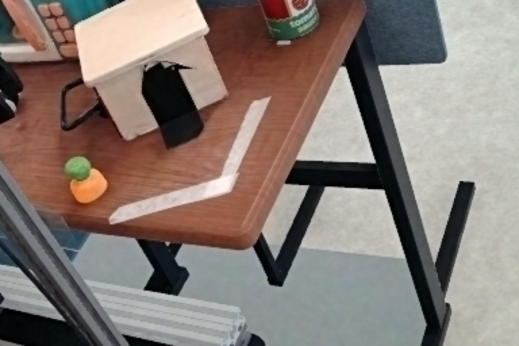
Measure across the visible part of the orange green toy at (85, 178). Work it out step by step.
True size ≈ 5.2 cm
Endpoints: (74, 156), (95, 199)
Size in pixels = √((95 - 74)² + (199 - 156)²) = 48 px
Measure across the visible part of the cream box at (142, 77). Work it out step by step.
True size ≈ 13.1 cm
Endpoints: (101, 97), (207, 47)
Size in pixels = √((207 - 101)² + (97 - 47)²) = 117 px
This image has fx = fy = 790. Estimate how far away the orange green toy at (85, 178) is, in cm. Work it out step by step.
Depth = focal length · true size / size in pixels = 790 · 5.2 / 48 = 85.6 cm
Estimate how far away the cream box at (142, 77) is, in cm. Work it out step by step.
Depth = focal length · true size / size in pixels = 790 · 13.1 / 117 = 88.5 cm
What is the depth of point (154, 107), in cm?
89.7
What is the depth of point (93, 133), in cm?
96.0
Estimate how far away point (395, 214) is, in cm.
114.1
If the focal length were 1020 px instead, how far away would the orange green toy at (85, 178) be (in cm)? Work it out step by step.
Depth = focal length · true size / size in pixels = 1020 · 5.2 / 48 = 110.5 cm
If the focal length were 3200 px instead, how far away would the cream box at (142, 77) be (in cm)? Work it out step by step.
Depth = focal length · true size / size in pixels = 3200 · 13.1 / 117 = 358.3 cm
